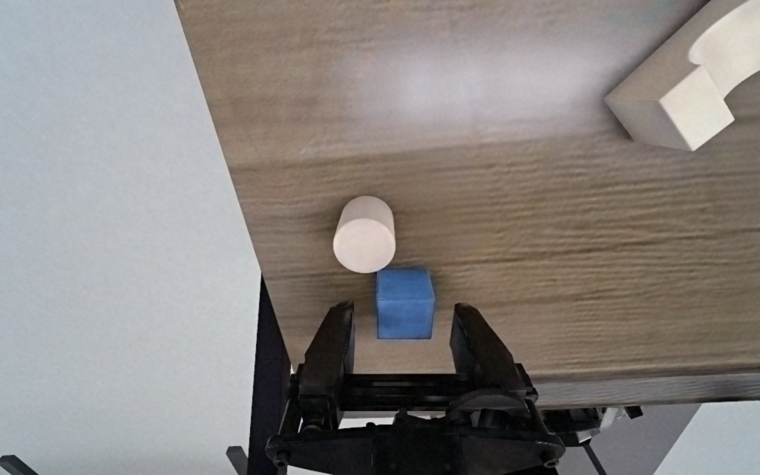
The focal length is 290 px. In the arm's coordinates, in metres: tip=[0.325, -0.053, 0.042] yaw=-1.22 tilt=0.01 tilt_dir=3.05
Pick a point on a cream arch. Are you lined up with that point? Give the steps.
Cream arch: at (729, 47)
Going straight down, the gripper lands at: (399, 288)
Offset right in the image ≈ 0.120 m
Offset up in the image ≈ 0.124 m
Image right, in the arm's axes = (cos(yaw), sin(yaw)) = (cos(-1.22), sin(-1.22)) = (0.344, -0.939)
Image up, in the arm's axes = (-sin(yaw), cos(yaw)) = (0.939, 0.344)
Move = offset right × image right + offset up × image up = 0.120 × (0.344, -0.939) + 0.124 × (0.939, 0.344) = (0.158, -0.070) m
New position = tip + move = (0.325, -0.053) + (0.158, -0.070) = (0.483, -0.123) m
Distance to move = √(0.158² + (-0.070)²) = 0.173 m
Lined up (within 0.02 m)? 0.173 ≥ 0.02, so no
